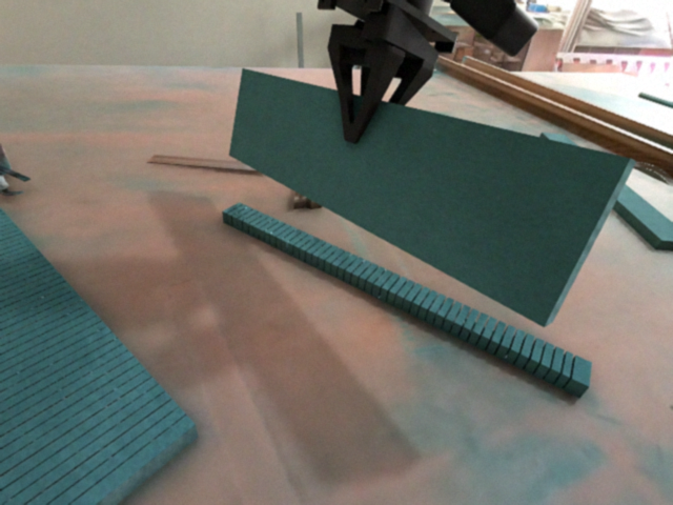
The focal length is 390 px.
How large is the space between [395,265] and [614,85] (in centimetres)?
145.7

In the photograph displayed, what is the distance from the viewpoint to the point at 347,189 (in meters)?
0.337

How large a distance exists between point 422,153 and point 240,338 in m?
0.212

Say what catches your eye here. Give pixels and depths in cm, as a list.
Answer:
- teal grooved strip (427,310): 36.0 cm
- teal panel (553,210): 22.0 cm
- long brown wooden rail (505,84): 104.3 cm

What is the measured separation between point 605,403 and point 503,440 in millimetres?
103

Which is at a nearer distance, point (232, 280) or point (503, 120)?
point (232, 280)

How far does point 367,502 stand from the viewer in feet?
0.785

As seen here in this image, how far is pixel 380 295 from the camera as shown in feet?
1.250

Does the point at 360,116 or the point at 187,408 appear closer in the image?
the point at 187,408

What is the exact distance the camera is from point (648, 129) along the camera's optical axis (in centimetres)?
84.0

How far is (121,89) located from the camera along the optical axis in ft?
2.755

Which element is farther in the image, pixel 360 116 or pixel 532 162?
pixel 360 116

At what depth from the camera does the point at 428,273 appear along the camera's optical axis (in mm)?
426

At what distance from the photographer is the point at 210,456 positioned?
253mm

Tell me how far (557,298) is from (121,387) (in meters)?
0.288

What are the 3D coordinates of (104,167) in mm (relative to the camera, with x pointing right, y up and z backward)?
(-332, 121, -552)

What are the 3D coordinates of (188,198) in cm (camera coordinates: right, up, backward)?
(-19.4, 7.1, -50.7)

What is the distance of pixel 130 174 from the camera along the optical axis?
54.4 cm
